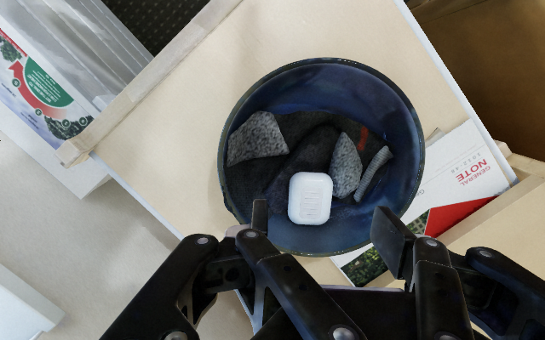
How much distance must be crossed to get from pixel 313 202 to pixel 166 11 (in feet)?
2.87

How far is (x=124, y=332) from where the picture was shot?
0.07 metres

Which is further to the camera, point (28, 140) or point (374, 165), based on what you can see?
point (28, 140)

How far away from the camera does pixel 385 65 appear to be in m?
0.29

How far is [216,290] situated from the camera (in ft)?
0.37

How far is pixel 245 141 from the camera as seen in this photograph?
284 mm

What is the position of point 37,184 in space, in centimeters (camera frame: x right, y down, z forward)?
(-31.4, 1.9, 38.9)

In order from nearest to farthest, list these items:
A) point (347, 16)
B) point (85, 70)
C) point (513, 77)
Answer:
1. point (347, 16)
2. point (513, 77)
3. point (85, 70)

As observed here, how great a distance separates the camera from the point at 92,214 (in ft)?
1.41

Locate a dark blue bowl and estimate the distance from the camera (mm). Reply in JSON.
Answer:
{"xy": [329, 78], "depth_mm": 269}

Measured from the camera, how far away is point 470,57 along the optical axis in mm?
440

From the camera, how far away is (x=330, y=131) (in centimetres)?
28.6

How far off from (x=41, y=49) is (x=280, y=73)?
344 millimetres

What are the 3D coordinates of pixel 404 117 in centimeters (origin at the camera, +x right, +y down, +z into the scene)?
(11.8, -4.7, 26.0)

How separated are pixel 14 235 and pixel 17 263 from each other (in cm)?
3.6

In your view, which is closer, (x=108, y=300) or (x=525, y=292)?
(x=525, y=292)

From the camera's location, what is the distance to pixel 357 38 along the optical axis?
288 mm

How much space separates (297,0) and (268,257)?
0.27 meters
